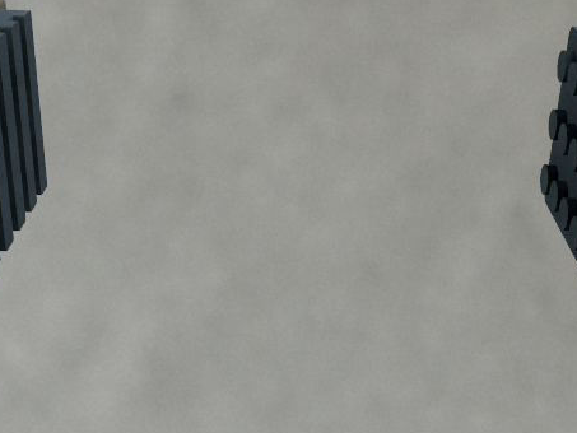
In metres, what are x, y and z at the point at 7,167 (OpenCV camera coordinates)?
(-0.026, -0.005, 0.088)

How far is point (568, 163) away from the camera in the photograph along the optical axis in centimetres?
8.8

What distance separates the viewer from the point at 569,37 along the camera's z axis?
92mm

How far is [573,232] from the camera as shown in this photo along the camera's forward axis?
8.5 centimetres

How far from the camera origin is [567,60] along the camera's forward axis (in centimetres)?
8.9

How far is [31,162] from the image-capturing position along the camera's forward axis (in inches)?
3.69

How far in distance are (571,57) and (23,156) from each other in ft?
0.176

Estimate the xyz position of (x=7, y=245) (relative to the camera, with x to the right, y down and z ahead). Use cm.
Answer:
(-2.6, 0.3, 8.7)

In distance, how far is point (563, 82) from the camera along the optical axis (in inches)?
3.59

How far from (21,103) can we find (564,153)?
5.2cm

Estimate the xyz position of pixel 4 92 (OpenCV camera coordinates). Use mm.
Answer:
(-26, -11, 85)

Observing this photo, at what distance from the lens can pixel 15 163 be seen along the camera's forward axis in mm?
89

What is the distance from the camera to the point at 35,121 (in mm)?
95

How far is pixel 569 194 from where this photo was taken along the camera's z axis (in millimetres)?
91
